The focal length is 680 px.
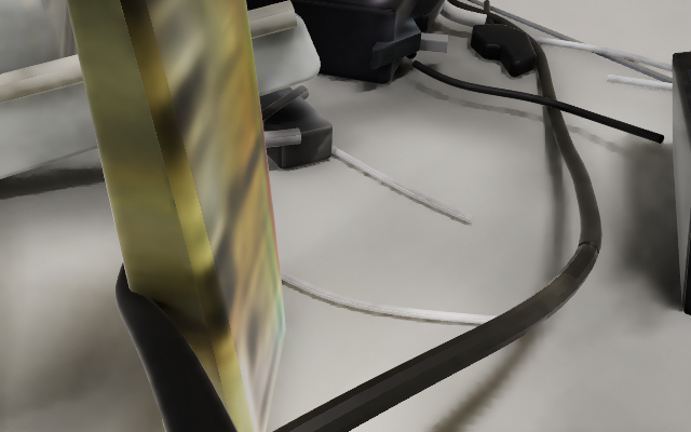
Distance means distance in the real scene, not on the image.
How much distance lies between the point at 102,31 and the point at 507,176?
197 mm

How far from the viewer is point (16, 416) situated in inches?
6.52

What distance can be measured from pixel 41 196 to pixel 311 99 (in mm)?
124

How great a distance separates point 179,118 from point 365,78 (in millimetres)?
227

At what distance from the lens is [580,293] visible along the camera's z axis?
21.1 cm

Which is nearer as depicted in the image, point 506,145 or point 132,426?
point 132,426

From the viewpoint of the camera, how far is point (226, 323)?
129mm

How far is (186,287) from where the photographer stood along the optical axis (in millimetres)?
121

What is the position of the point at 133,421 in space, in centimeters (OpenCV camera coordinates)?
(-5.2, 5.0, 16.6)

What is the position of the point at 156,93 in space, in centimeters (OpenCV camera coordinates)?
(-2.7, -1.8, 9.8)

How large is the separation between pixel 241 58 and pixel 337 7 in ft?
0.58

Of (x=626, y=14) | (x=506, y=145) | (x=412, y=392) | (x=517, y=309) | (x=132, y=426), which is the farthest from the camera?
(x=626, y=14)

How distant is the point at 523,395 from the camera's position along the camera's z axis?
0.18 m

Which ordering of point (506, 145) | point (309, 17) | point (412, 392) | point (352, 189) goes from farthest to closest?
point (309, 17) > point (506, 145) > point (352, 189) > point (412, 392)

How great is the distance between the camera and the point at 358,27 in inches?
12.21

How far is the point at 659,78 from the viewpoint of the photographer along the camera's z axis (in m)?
0.35

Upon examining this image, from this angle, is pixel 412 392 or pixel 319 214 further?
pixel 319 214

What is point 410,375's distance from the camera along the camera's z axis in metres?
0.11

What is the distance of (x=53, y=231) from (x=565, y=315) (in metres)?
0.17

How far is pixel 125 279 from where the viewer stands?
0.13 metres

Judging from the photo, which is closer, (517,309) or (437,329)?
(517,309)

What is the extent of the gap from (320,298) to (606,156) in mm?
147

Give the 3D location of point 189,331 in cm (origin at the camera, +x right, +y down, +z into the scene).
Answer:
(-2.9, 2.2, 12.8)
